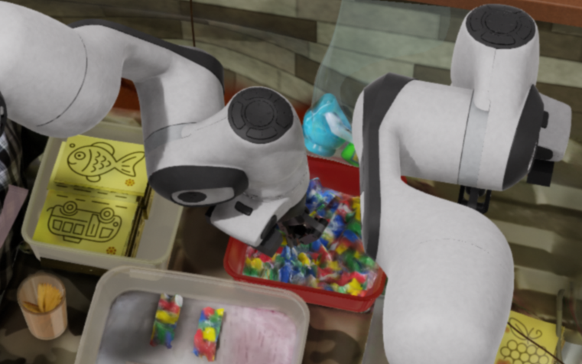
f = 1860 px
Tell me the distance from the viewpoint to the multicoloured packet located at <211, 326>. 2.33 m
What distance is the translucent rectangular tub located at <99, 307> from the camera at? 2.33 m
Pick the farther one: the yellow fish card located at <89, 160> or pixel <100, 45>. the yellow fish card located at <89, 160>
